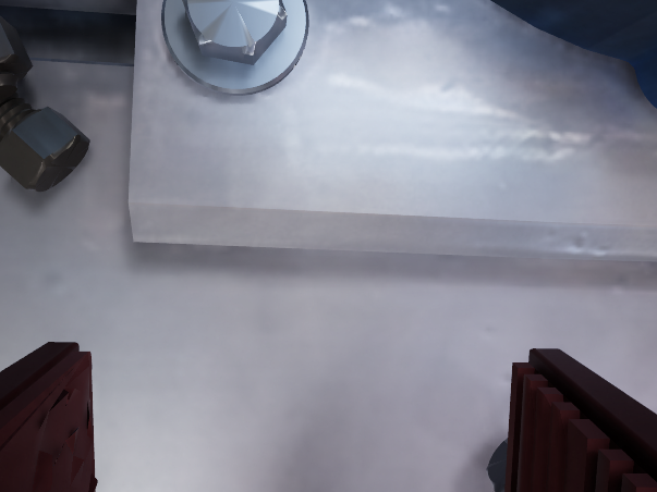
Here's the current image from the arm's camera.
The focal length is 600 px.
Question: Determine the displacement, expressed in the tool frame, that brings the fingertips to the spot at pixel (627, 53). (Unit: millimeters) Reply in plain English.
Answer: The TCP reaches the spot at pixel (627, 53) after a tool-frame translation of 73 millimeters to the right, 58 millimeters up and 66 millimeters forward.

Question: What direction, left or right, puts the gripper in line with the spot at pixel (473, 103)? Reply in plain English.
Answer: The spot at pixel (473, 103) lies to the gripper's right.

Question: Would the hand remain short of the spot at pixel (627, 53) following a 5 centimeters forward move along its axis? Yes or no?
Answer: Yes

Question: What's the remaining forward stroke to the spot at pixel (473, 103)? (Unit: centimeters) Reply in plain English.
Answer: The axial distance from the jaws to the spot at pixel (473, 103) is 6.9 centimeters.

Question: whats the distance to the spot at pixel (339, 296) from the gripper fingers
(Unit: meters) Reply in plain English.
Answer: Measured at the fingertips, my distance to the spot at pixel (339, 296) is 0.089 meters.

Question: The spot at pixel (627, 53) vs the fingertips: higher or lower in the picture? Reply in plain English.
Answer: The spot at pixel (627, 53) is higher in the picture.

